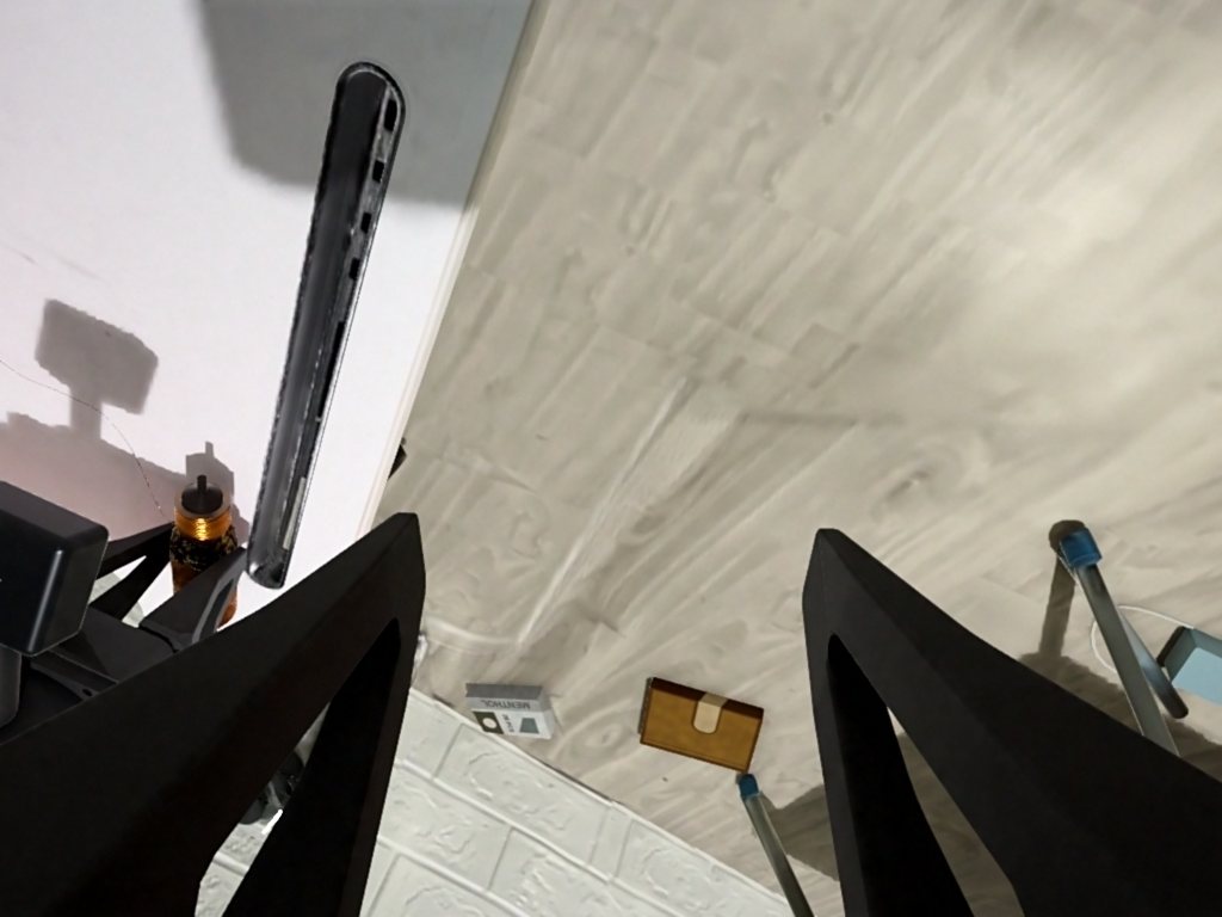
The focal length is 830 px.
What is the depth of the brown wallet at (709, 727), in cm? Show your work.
Physical size ≈ 11.4 cm
Opposite edges: (645, 709), (756, 741)
Apparent size = √((756 − 645)² + (741 − 709)²) = 116 px
Depth = focal length × physical size / apparent size = 830 × 11.4 / 116 = 81.6 cm
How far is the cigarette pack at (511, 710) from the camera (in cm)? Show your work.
Physical size ≈ 9.0 cm
Opposite edges: (471, 709), (552, 712)
Apparent size = √((552 − 471)² + (712 − 709)²) = 81 px
Depth = focal length × physical size / apparent size = 830 × 9.0 / 81 = 92.2 cm
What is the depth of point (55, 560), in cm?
25.1
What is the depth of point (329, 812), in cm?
9.5
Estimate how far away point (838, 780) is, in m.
0.101
